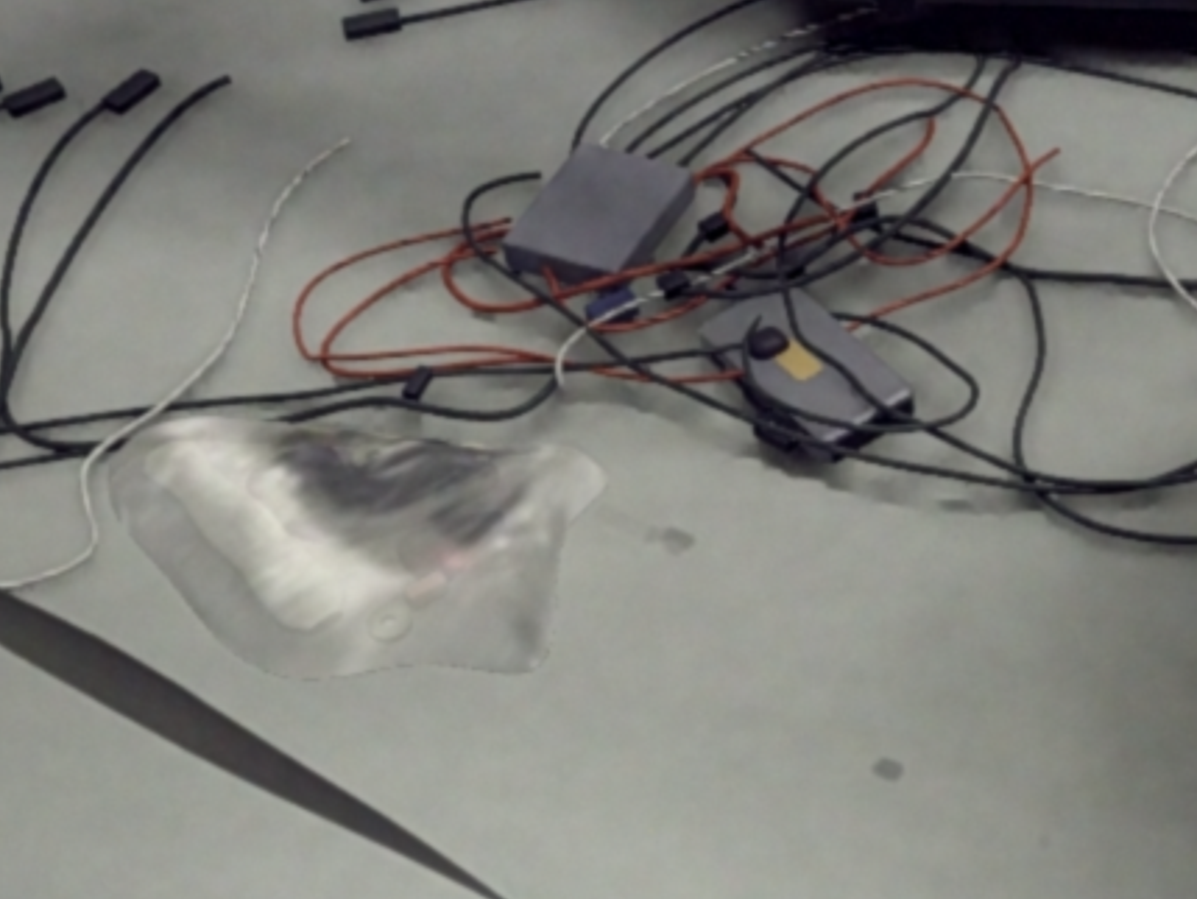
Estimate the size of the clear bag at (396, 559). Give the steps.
Real size: about 22.2 cm
Edge pixels: (131, 538), (557, 572)
Size in pixels = sqrt((557 - 131)^2 + (572 - 538)^2) = 427 px
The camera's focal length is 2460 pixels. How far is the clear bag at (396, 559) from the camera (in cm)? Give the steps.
Depth = focal length * real size / size in pixels = 2460 * 22.2 / 427 = 127.9 cm
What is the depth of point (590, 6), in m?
1.54
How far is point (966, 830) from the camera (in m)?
1.10
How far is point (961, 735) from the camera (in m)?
1.14
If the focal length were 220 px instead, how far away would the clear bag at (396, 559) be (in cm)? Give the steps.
Depth = focal length * real size / size in pixels = 220 * 22.2 / 427 = 11.4 cm
